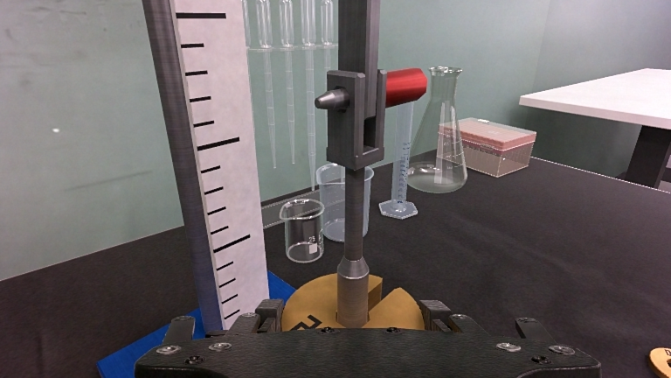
camera to the stem located at 347,128 distance pls
Use mm. Return JSON.
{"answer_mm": 103}
camera to the clear conical flask located at 442,169 distance pls
Use mm. Return JSON.
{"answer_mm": 459}
camera to the pipette tip box located at 495,156 distance pls
Use mm. Return JSON.
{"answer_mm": 518}
camera to the point at 220,96 distance pls
Use mm. Return JSON.
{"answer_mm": 157}
